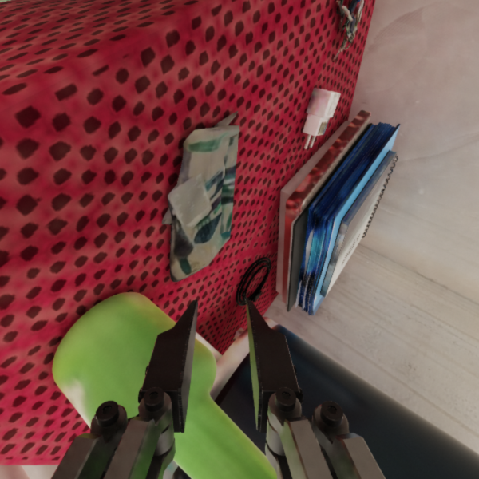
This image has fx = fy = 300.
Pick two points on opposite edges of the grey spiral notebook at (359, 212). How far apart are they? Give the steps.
True span ~ 26.5 cm
Edge pixels: (323, 296), (382, 159)
Span in the image = sqrt((382 - 323)**2 + (296 - 159)**2) = 149 px
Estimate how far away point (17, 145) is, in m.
0.129
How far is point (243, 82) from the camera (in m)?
0.235
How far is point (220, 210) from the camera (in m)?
0.279
